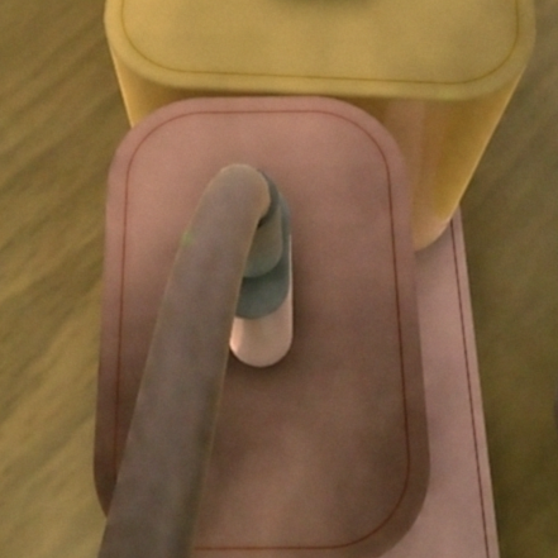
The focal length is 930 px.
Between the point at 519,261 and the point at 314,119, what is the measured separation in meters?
0.082

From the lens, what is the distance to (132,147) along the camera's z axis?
8.6 centimetres

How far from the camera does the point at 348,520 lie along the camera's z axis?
0.075 m

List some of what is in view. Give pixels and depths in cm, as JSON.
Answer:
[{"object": "pink usb cable", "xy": [196, 366], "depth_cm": 3.6}]

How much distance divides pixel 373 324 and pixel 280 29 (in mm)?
31

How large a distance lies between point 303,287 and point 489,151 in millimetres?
94

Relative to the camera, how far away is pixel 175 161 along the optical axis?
85 millimetres

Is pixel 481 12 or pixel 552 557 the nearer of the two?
pixel 481 12

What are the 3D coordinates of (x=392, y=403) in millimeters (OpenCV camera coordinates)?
(9, 10, 78)

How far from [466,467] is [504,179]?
63 millimetres

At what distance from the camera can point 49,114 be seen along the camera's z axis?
0.167 m

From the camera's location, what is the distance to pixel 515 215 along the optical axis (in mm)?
162

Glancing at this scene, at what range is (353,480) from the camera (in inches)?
3.00

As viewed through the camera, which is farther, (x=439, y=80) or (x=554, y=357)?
(x=554, y=357)

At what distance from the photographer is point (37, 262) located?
0.157 m

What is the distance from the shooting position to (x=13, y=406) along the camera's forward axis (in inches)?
5.87

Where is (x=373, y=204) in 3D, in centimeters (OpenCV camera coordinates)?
(0.9, -0.7, 8.4)
